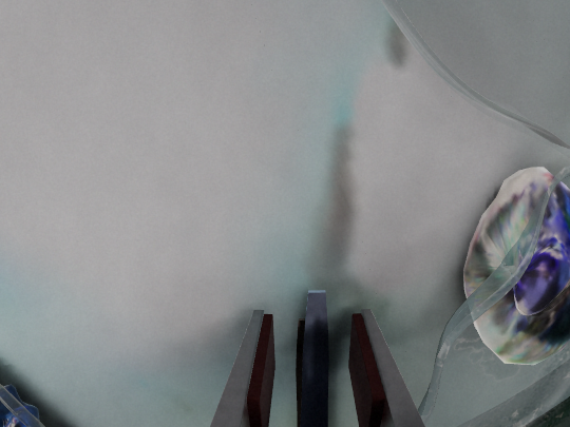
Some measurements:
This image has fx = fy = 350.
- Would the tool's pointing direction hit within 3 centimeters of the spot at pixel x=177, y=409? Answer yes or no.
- No
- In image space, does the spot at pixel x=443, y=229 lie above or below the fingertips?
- Above
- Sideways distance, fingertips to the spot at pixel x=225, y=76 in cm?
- Left by 2.8 centimeters
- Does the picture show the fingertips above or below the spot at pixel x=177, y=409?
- Above
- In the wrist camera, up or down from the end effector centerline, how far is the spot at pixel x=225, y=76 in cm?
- Up by 8.8 centimeters
